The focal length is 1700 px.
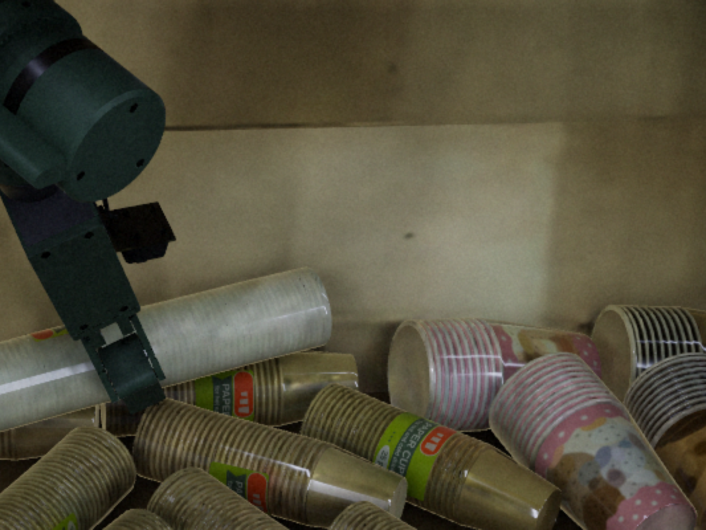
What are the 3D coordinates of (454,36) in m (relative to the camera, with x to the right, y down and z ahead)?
(0.063, -0.141, 1.048)

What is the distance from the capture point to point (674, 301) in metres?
1.178

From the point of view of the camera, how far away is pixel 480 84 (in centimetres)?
106.7

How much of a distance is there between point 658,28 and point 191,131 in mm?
302

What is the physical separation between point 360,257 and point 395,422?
0.124 m

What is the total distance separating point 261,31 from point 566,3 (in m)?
0.191

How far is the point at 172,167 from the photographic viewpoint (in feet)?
3.455

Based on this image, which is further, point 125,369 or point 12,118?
point 125,369

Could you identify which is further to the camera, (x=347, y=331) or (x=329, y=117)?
(x=347, y=331)

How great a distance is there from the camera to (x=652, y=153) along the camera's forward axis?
1.117 metres

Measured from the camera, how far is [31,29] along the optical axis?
2.291ft

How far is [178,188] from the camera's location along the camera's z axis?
1.061m

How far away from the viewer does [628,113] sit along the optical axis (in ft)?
3.605

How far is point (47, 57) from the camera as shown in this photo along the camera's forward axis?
0.686 m

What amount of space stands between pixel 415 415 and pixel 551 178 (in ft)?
0.608

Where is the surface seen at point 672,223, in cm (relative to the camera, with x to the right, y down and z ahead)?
(21.6, -2.8, 114.7)

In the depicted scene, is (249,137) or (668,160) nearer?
(249,137)

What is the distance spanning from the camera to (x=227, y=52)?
102.3cm

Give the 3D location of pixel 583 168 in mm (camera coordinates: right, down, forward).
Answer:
(151, -63, 1112)

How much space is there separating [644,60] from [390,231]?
196 millimetres

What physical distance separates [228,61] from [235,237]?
0.121 metres

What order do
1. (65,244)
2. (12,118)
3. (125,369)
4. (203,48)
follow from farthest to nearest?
1. (203,48)
2. (125,369)
3. (65,244)
4. (12,118)

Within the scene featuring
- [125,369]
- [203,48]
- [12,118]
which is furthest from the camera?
[203,48]
